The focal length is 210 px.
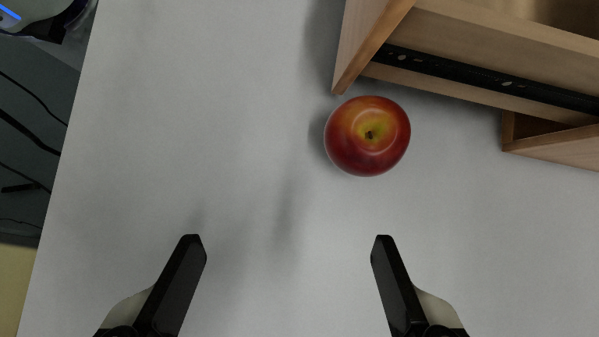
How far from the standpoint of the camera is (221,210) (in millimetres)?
231

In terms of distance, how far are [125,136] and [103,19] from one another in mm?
136

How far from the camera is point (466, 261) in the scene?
0.846 ft

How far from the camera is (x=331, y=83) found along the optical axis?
0.259 meters

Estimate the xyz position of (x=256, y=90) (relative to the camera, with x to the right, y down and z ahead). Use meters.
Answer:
(-0.050, -0.092, 0.247)

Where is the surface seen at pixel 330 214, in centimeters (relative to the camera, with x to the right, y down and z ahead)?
(3.6, 5.3, 24.4)

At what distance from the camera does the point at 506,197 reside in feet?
0.893

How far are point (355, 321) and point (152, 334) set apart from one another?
0.760 feet

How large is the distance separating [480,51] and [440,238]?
205 millimetres

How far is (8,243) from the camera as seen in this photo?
0.256 m

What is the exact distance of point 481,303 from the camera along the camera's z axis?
255mm

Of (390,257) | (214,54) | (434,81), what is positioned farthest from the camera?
(214,54)

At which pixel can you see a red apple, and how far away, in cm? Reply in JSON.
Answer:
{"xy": [352, 145], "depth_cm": 18.2}

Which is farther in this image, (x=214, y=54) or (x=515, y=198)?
(x=515, y=198)

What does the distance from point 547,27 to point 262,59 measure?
0.240 metres

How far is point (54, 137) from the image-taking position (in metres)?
0.903

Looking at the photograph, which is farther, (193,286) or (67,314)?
(67,314)

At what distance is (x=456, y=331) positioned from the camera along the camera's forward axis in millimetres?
69
